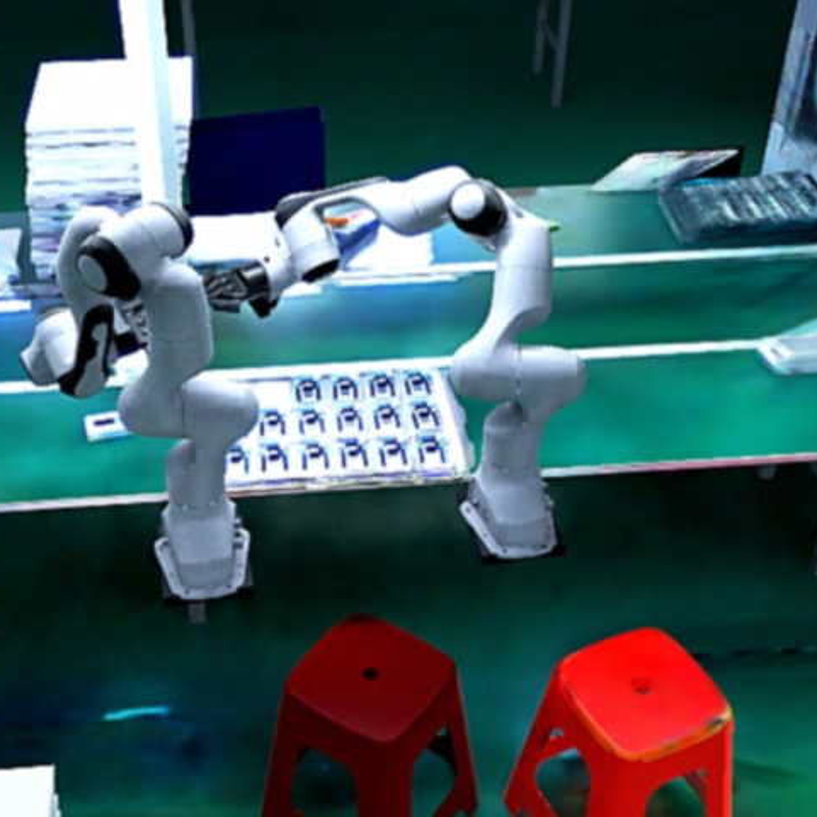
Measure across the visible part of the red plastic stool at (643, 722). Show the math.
True span ~ 43.1 cm
Edge pixels: (532, 722), (731, 722)
Apparent span = 731 - 532 = 199 px
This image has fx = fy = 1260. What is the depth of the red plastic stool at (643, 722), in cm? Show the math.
Distance = focal length * true span / apparent span = 1260 * 43.1 / 199 = 272.9 cm
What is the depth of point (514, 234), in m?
2.381
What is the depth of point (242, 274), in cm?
264.2
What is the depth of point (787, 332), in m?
3.159
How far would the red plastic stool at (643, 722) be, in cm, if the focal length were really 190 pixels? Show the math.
Distance = focal length * true span / apparent span = 190 * 43.1 / 199 = 41.2 cm
